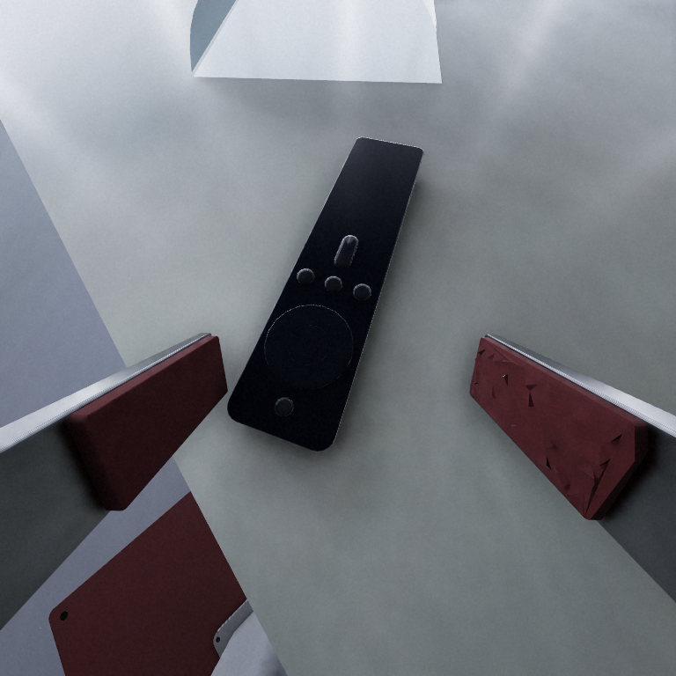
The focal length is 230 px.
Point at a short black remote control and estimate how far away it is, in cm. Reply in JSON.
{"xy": [366, 194], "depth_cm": 10.8}
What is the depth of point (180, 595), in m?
0.390
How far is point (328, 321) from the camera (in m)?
0.084
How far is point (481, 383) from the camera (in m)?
0.074
